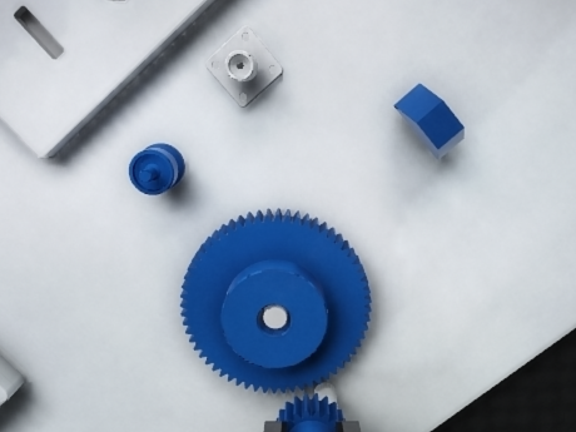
Operator: Camera-to-small blue cylinder at (152,172) range? Tell me briefly.
Robot: That's 0.170 m.
Operator: Which one is more in the foreground, the surface at (433,263) or the blue block at (428,110)? Tell me briefly.
Robot: Going with the blue block at (428,110).
Operator: The small blue cylinder at (152,172) from the blue block at (428,110), distance? Tell me briefly.
Robot: Around 0.080 m, point to point.
Operator: Estimate how far from the lens the surface at (112,200) is. Tell me briefly.
Robot: It's 0.193 m away.
